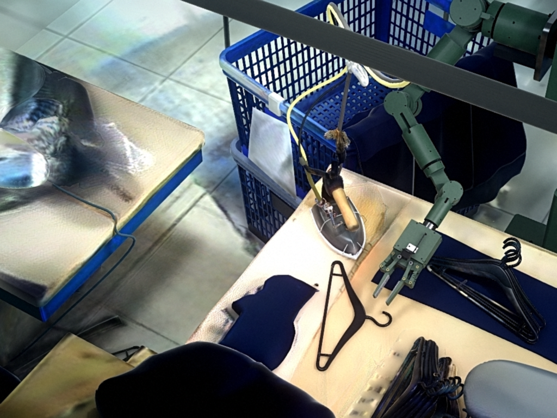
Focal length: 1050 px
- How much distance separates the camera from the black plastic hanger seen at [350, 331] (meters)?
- 2.74 metres
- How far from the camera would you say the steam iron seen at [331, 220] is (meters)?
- 2.91 metres
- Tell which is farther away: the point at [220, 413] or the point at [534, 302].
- The point at [534, 302]
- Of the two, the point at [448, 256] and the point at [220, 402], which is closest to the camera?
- The point at [220, 402]
